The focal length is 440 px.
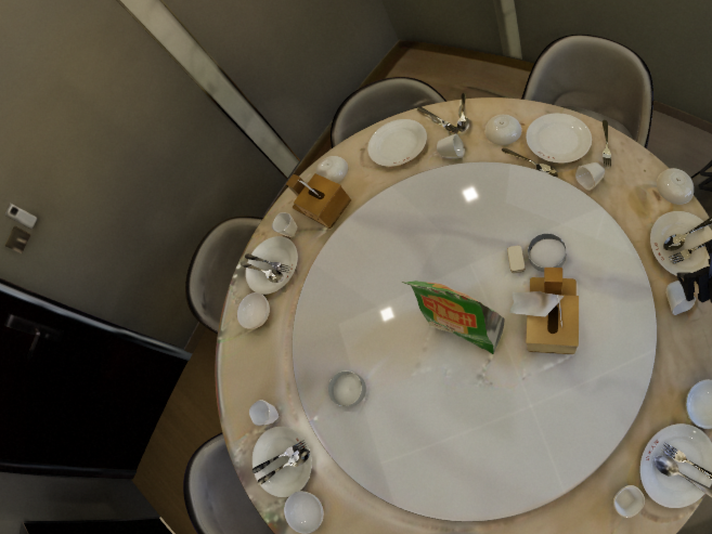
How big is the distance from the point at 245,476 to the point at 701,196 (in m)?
1.750

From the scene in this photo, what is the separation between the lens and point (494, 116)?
128.5cm

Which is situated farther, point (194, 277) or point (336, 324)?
point (194, 277)

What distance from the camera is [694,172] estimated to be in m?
1.688

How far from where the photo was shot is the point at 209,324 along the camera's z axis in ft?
5.105

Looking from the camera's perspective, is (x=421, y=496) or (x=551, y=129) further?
(x=551, y=129)

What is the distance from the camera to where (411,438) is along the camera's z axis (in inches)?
39.86

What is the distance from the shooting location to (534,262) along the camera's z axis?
104.3 centimetres

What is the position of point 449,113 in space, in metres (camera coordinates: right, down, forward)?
(0.304, -0.532, 1.403)

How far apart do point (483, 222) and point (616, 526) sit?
0.867 m

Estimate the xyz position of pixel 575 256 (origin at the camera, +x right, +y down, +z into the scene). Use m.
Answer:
(0.562, -0.040, 1.019)

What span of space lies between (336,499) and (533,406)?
573mm

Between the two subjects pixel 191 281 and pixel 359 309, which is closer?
pixel 359 309

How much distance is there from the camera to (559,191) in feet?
3.631

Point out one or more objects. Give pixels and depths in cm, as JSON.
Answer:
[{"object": "white plate", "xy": [683, 490], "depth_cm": 70.1}]

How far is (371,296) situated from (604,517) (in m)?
0.845

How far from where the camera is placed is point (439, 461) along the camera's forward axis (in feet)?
3.151

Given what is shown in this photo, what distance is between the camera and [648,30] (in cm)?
152.7
